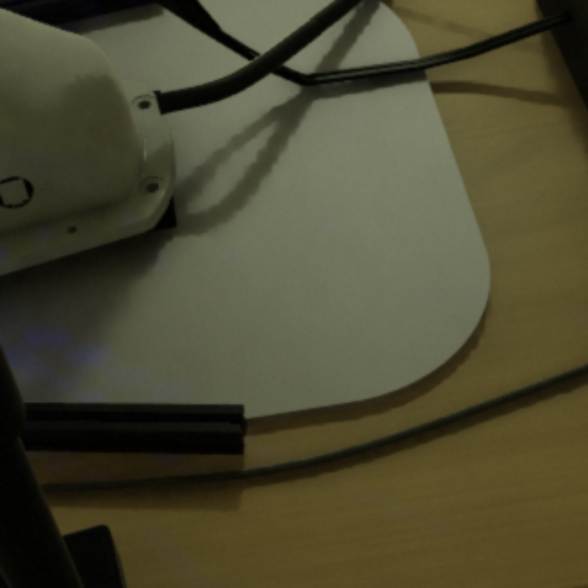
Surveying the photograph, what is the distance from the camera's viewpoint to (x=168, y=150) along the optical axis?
2.425ft

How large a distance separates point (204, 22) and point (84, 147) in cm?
12.9

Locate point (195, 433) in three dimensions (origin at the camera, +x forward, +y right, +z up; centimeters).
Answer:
(59.8, -5.1, -7.2)

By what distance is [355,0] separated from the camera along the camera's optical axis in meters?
0.834

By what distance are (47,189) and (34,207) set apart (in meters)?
0.015

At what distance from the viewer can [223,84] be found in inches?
28.47

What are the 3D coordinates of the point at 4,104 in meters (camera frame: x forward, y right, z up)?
(0.654, -0.160, 0.105)

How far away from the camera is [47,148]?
668 mm

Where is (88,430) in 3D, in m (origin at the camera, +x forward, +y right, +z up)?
(0.603, -0.107, -0.071)

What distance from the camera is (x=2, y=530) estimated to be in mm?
443

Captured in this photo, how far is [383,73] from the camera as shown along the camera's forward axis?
80.1 cm

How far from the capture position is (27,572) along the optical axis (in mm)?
468

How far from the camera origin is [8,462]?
42.0cm

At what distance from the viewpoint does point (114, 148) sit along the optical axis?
69.2 cm
